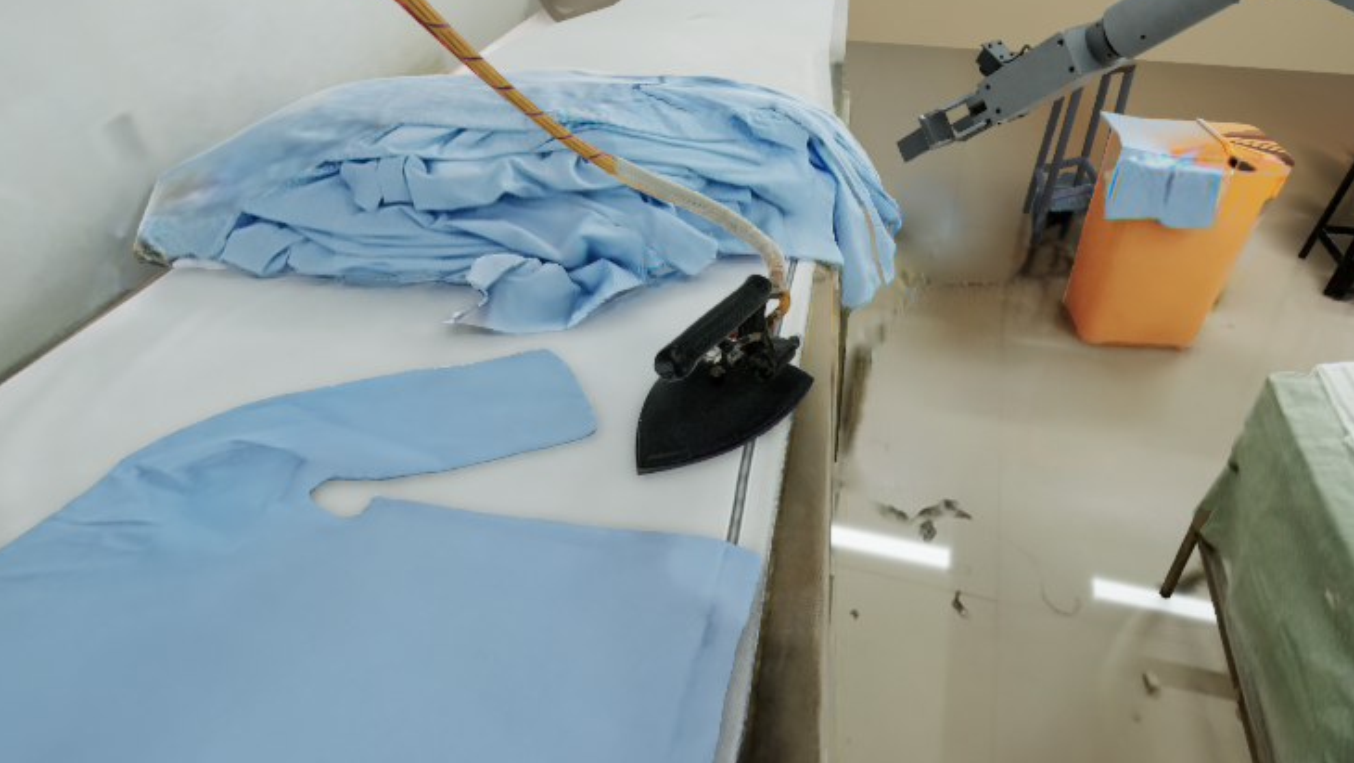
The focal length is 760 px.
Operator: What's the distance from my viewpoint to the orange bin @ (1175, 205), in m?
Robot: 1.98
Operator: Give an estimate of the overall length of the orange bin @ (1175, 205). Give it in m.
Robot: 0.69
Operator: The black iron @ (733, 400) is how far from the camera, in m?
Robot: 0.73
